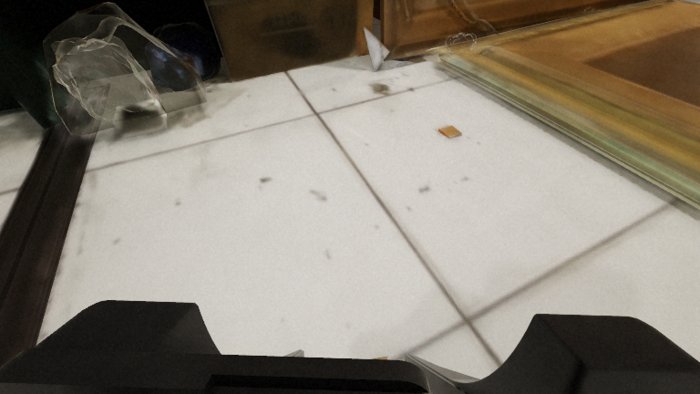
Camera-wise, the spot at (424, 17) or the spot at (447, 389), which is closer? spot at (447, 389)
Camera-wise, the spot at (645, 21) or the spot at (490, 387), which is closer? spot at (490, 387)
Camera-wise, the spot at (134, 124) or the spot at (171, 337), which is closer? spot at (171, 337)
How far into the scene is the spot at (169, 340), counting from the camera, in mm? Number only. 43
